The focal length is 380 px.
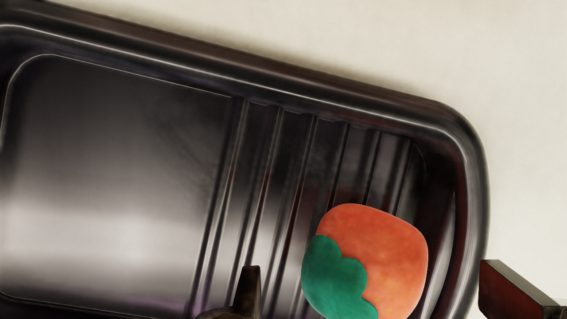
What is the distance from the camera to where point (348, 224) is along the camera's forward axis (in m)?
0.160

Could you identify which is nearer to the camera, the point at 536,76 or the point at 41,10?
the point at 41,10

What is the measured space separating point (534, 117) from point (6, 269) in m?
0.280

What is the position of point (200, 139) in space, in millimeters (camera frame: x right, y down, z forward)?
(-40, -10, 185)

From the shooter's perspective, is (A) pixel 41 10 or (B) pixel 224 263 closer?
(A) pixel 41 10

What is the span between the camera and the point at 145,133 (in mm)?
182

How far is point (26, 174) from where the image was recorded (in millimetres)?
177

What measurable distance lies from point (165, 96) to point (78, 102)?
0.040m

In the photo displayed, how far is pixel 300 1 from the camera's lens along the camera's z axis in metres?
0.186

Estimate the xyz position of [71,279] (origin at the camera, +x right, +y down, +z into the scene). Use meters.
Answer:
(-0.103, 0.058, 0.185)

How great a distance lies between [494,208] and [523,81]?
70mm

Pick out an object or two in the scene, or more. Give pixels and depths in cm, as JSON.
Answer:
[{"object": "light red plush fruit", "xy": [335, 276], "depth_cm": 15.6}]

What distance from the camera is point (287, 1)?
18.5 centimetres

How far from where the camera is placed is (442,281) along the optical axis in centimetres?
18.4

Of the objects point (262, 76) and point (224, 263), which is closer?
point (262, 76)

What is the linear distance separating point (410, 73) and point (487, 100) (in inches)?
1.80

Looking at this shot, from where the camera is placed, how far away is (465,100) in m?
0.202

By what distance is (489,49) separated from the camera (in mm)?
200
